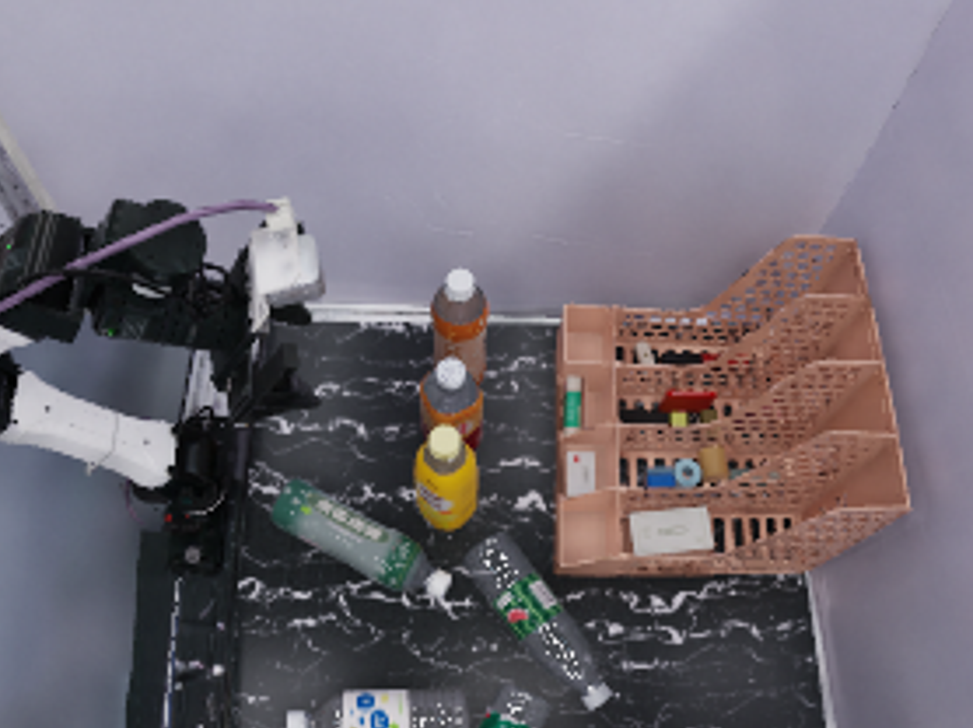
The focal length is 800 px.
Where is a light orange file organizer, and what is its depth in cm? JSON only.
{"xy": [876, 470], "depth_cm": 77.6}
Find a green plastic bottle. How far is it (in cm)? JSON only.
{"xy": [397, 558], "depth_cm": 84.9}
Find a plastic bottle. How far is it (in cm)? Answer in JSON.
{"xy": [484, 558], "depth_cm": 85.6}
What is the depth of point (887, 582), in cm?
77.3
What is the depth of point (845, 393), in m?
0.848
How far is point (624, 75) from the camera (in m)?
0.780
